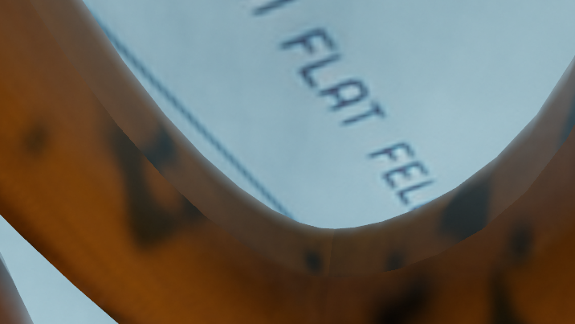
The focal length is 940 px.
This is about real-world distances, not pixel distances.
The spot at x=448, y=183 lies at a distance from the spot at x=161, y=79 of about 1.5in.
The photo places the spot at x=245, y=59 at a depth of 3.8in.
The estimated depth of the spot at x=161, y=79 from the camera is 3.9in.
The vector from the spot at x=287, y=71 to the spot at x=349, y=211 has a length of 1.0in.
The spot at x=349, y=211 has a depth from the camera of 4.7in.
